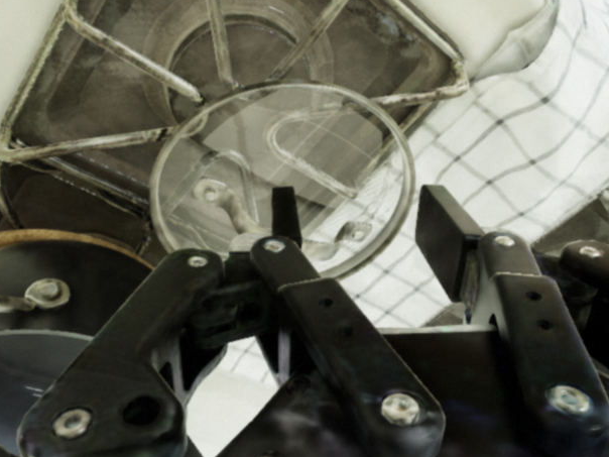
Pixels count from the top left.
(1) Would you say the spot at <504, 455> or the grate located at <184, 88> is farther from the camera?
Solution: grate located at <184, 88>
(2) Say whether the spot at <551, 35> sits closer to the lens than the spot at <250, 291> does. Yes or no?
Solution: no
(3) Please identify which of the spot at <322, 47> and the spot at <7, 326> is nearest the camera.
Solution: spot at <7, 326>
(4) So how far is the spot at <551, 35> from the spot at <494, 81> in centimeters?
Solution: 4.1
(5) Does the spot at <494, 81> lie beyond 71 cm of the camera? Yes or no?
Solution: no
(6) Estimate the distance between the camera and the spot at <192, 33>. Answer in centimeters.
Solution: 31.3
